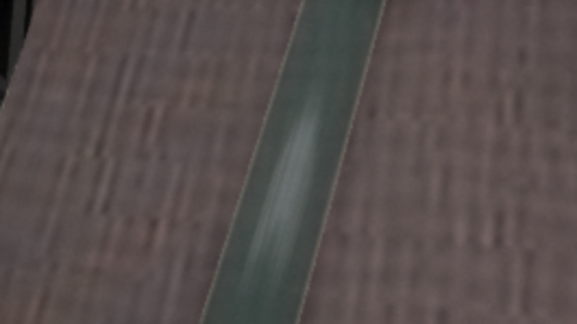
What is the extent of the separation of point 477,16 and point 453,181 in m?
0.062

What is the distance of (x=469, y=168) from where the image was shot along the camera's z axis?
20.0cm

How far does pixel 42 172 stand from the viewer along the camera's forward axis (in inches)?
8.18

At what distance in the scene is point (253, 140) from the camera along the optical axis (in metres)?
0.207

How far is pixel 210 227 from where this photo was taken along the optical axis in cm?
19.9

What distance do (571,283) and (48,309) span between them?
0.544 ft

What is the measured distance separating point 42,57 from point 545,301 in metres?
0.196

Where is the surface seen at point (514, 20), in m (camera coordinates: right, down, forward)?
(0.077, -0.050, 0.215)

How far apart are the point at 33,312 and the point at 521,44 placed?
0.191m

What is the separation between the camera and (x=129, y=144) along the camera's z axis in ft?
0.686

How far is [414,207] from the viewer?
19.7cm

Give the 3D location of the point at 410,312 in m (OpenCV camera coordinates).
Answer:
(0.036, 0.046, 0.188)

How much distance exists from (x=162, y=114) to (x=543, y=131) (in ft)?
0.424

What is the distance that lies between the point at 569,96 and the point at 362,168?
0.071m

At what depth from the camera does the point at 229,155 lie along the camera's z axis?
0.206m

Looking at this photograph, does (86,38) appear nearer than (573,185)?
No

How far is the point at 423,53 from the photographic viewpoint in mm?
213

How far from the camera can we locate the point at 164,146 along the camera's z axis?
20.8 centimetres

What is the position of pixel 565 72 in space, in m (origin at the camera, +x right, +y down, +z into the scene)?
(0.090, -0.030, 0.208)
